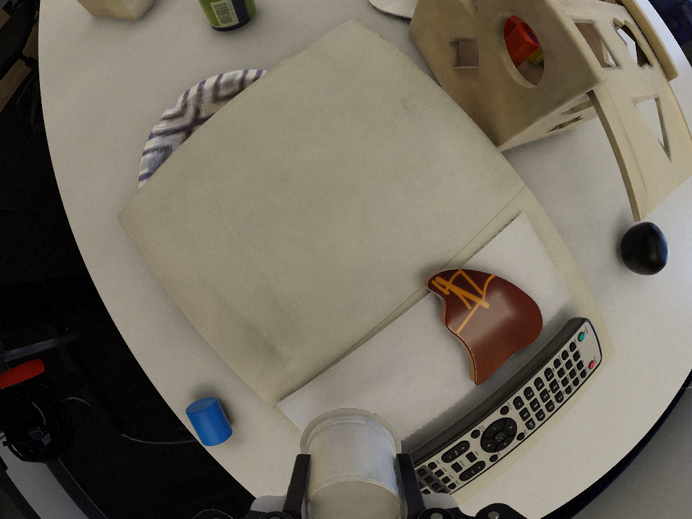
distance from camera to the short blue cylinder? Reply in plain English.
The short blue cylinder sits about 7.8 inches away.
Tell me the end-effector-frame translation to the toy steak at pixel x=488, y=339. Reply in plain English.
Head 3.5 inches right, 1.8 inches up and 2.3 inches forward.
With respect to the gripper, is the short blue cylinder located on the left or on the right? Reply in plain English.
Left, judging by the image.
